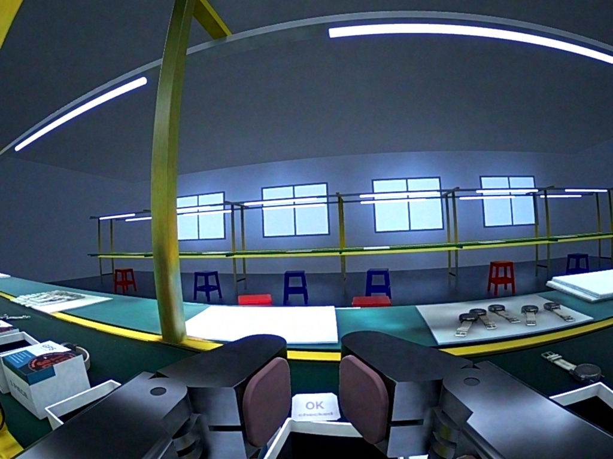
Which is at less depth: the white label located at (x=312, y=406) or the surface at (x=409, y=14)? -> white label located at (x=312, y=406)
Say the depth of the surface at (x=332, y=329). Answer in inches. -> 24.1
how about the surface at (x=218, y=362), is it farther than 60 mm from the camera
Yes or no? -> Yes
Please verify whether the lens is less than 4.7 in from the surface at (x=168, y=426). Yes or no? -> Yes
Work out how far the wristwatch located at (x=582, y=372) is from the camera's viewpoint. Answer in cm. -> 23.1
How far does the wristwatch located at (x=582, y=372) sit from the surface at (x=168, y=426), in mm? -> 463
